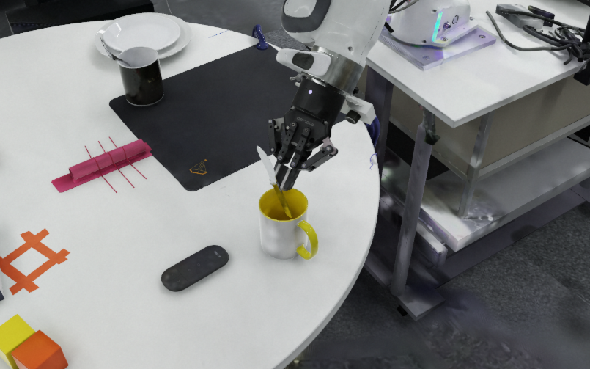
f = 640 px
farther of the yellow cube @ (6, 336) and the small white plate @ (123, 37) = small white plate
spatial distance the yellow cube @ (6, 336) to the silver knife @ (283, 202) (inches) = 18.0
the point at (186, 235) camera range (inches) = 44.2
